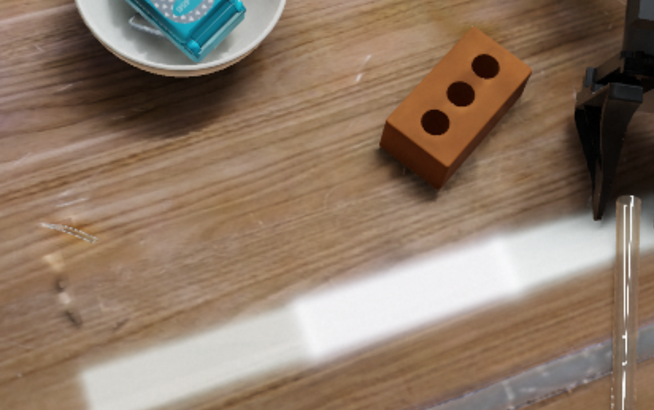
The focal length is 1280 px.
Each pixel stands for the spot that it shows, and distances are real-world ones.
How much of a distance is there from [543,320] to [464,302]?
0.053 m

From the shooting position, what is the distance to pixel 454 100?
0.885 meters

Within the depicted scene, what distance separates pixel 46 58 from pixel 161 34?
8.3 centimetres

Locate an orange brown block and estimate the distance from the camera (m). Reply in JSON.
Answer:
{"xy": [451, 97], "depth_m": 0.881}

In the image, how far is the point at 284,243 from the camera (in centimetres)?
84.4

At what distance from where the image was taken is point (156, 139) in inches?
34.11

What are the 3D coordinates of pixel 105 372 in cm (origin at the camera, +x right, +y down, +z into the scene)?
(-13.5, 10.2, 80.1)

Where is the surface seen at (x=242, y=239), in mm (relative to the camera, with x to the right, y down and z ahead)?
(-55, 22, 843)

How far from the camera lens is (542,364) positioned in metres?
0.826

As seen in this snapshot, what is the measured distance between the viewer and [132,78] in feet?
2.897

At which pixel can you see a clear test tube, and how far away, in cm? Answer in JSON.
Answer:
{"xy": [630, 321], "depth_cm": 82.6}

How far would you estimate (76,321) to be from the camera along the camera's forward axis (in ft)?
2.665

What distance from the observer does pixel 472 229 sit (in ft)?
2.819

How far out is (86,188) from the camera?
0.848 meters
